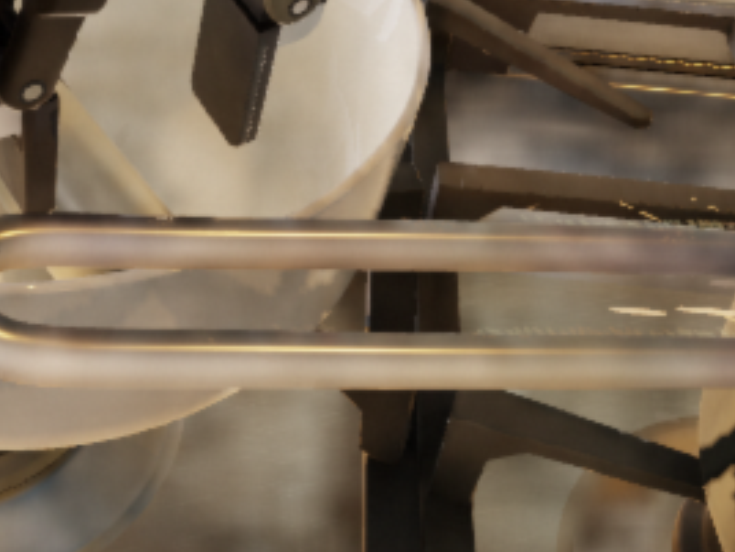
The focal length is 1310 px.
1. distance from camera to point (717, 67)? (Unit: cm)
Around 47.1 centimeters.
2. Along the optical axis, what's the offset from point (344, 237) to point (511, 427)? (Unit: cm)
About 12.4 centimeters further away.
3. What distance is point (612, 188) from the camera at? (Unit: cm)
36.2 centimeters, roughly.
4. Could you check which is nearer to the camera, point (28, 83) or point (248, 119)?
I'd say point (28, 83).
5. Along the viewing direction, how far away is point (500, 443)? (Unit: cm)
The camera is 29.9 centimeters from point (500, 443).
